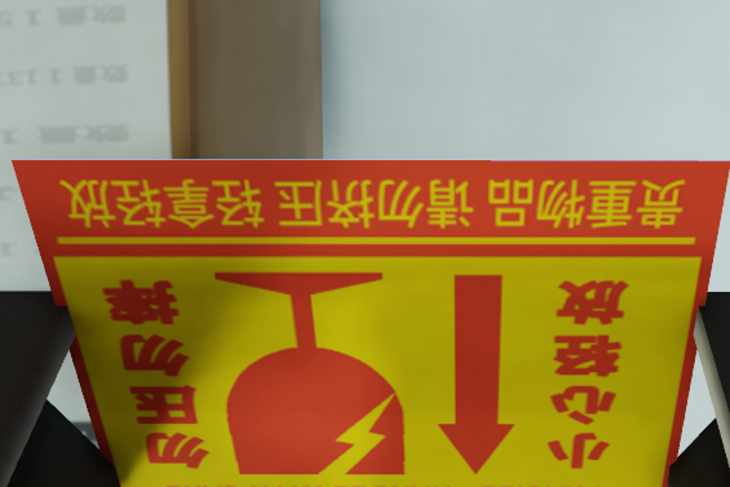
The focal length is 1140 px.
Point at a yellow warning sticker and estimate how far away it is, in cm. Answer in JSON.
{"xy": [517, 429], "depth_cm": 9.4}
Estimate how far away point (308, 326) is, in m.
0.087
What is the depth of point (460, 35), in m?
0.182
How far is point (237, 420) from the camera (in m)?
0.094
